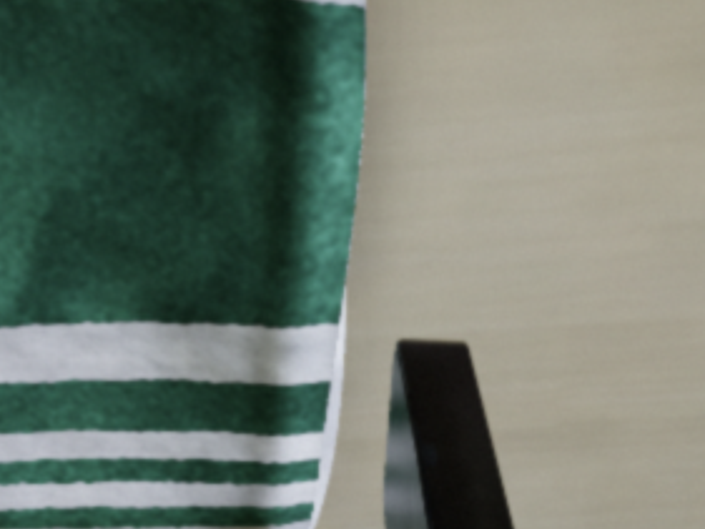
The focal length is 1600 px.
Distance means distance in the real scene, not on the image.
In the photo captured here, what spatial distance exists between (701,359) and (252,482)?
0.219 ft

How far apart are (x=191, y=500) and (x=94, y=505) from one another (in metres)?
0.01

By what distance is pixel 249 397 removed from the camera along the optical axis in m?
0.22

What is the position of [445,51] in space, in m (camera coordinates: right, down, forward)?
(0.011, -0.025, 0.188)

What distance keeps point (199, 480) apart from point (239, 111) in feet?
0.24

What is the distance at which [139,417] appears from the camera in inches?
8.83

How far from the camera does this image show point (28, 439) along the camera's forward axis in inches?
8.93

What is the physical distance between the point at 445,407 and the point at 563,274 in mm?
81

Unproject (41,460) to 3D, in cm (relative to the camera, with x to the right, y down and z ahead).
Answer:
(-4.5, 2.9, 23.0)

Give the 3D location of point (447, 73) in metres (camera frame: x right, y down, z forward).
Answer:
(0.011, -0.023, 0.191)

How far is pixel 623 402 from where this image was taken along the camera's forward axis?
24.0cm

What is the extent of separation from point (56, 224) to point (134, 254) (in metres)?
0.01

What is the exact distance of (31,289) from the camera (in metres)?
0.20

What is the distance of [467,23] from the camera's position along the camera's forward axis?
0.18 meters

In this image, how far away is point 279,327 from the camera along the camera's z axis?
21.0cm

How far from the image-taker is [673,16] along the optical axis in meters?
0.19

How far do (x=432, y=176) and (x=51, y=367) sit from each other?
5.8 cm

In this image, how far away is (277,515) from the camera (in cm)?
24.2
